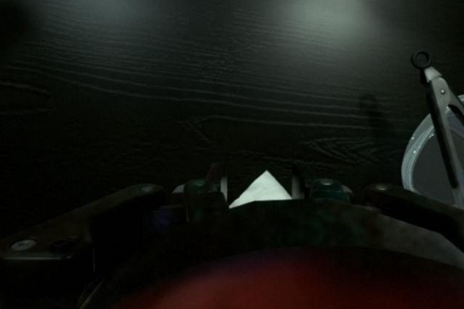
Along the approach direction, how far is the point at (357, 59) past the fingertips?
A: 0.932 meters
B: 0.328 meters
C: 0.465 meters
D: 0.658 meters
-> B
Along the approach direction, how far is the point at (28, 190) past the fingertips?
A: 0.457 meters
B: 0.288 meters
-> B
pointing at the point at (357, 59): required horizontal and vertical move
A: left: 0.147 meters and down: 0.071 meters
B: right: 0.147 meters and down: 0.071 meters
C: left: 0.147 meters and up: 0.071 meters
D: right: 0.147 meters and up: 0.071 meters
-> D
